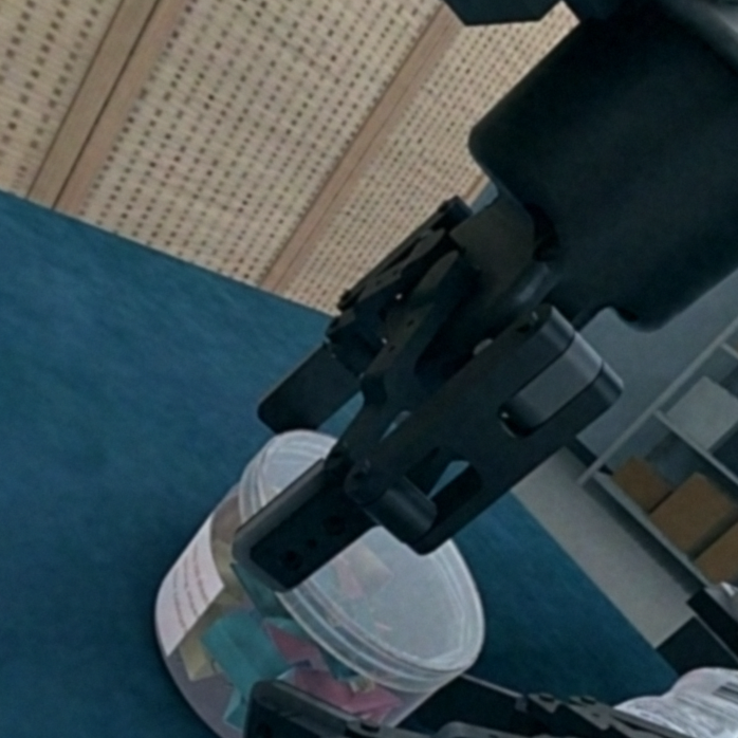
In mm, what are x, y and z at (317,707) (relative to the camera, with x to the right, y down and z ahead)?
(-14, 92, 205)

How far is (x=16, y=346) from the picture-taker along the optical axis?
1.169 ft

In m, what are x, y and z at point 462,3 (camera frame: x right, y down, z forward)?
(0.023, -0.097, 0.220)

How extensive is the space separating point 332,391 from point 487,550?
0.279 metres

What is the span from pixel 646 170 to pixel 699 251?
24mm

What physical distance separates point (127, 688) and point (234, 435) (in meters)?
0.203

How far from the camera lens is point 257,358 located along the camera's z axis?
0.545 metres

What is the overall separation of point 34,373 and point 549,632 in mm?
334

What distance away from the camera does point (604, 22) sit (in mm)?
197

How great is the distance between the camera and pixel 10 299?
38.9cm

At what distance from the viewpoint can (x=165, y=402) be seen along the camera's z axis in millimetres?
406

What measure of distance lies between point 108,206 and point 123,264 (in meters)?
0.562

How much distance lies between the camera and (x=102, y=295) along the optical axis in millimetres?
467

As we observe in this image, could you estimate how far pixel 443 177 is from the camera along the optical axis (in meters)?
1.599

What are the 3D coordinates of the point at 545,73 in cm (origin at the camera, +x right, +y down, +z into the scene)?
(4.1, -7.1, 20.2)

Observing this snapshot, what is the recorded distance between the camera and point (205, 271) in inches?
25.00

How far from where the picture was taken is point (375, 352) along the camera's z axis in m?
0.283

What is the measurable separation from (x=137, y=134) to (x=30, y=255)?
60.9cm
